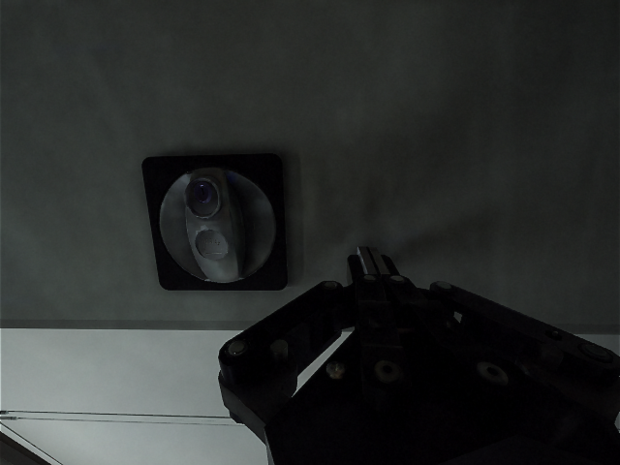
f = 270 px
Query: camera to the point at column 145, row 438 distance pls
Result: The point at column 145, row 438 lies at roughly 84.9 cm from the camera.
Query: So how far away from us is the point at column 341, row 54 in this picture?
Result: The depth of the point at column 341, row 54 is 14.7 cm.
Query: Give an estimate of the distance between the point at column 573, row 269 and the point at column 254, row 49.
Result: Measured point to point, the point at column 573, row 269 and the point at column 254, row 49 are 23.2 cm apart.
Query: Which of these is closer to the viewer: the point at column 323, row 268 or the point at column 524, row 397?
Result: In the comparison between the point at column 323, row 268 and the point at column 524, row 397, the closer to the camera is the point at column 524, row 397.
